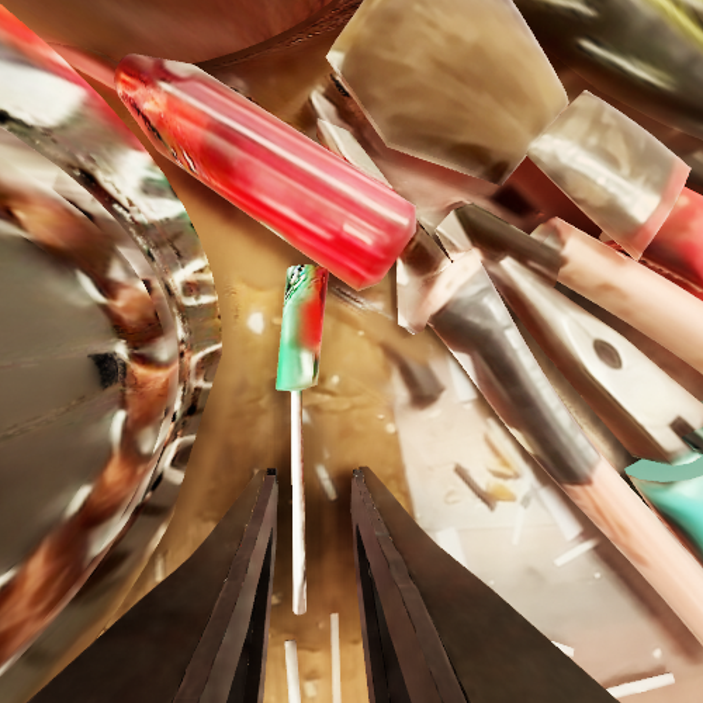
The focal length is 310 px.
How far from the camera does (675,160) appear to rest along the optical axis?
3.86 inches

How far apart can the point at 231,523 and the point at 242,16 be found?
14.0cm

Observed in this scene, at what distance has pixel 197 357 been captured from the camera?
0.087 m

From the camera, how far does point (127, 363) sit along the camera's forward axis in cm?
6.6

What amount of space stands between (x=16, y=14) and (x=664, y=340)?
8.45 inches

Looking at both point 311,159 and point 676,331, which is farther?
point 676,331

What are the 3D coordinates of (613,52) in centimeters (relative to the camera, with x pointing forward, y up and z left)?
(10.0, 9.4, -7.9)

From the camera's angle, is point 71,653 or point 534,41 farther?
point 534,41

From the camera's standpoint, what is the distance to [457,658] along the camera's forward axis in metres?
0.040

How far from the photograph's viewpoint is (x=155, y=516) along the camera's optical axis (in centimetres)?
8.4

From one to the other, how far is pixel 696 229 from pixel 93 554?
0.173 m

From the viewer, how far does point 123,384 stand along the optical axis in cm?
6.7

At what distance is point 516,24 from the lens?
90 mm

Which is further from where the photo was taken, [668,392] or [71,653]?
[668,392]

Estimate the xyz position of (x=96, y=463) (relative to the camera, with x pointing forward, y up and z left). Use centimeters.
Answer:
(6.6, -2.4, 5.8)

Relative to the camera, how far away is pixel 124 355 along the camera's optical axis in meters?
0.065

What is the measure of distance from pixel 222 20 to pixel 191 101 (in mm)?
35

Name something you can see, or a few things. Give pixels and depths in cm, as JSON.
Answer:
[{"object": "small screwdriver", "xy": [293, 363], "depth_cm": 8.2}, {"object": "red screwdriver", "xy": [340, 228], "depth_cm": 7.9}]
